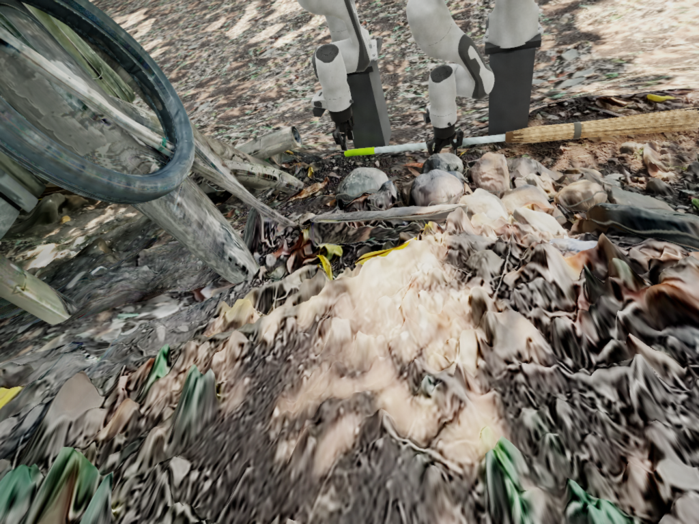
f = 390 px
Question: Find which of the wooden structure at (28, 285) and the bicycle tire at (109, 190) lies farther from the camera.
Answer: wooden structure

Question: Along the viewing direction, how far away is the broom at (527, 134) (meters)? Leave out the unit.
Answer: 1.38

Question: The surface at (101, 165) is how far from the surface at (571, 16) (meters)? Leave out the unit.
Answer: 2.74

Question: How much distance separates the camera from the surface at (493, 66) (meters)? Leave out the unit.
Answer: 1.33

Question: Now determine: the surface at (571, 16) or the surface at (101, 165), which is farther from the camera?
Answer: surface at (571, 16)

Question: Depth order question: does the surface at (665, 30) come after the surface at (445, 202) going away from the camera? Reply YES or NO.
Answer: YES

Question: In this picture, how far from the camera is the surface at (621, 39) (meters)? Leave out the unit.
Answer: 2.06

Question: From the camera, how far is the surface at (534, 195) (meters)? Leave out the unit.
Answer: 1.06

